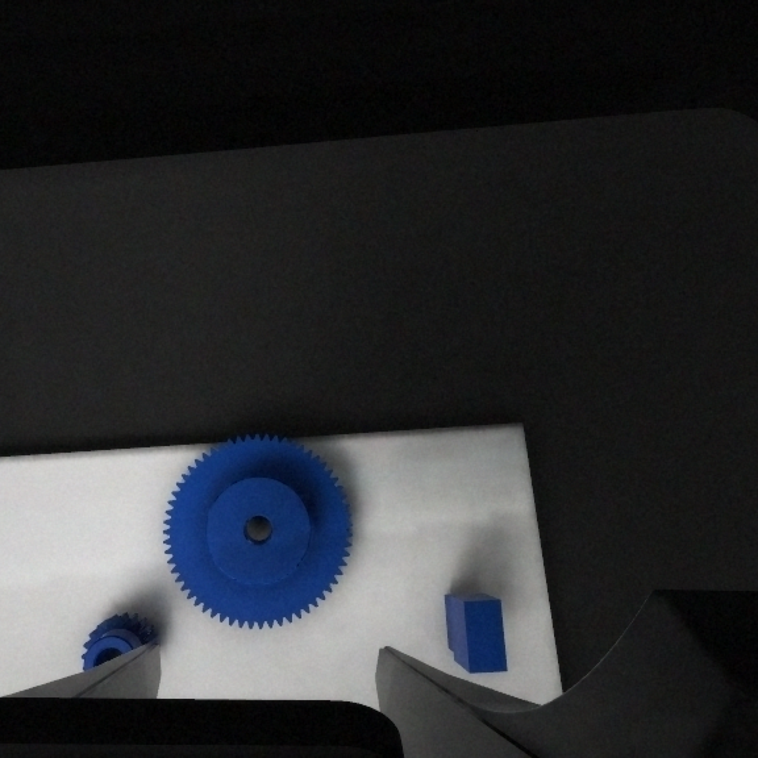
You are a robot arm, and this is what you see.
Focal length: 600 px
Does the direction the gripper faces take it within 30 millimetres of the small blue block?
No
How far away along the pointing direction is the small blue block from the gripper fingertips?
About 23 millimetres
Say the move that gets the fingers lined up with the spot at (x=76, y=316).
Left by 74 millimetres and up by 51 millimetres
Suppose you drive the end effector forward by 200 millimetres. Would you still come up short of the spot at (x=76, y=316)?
No
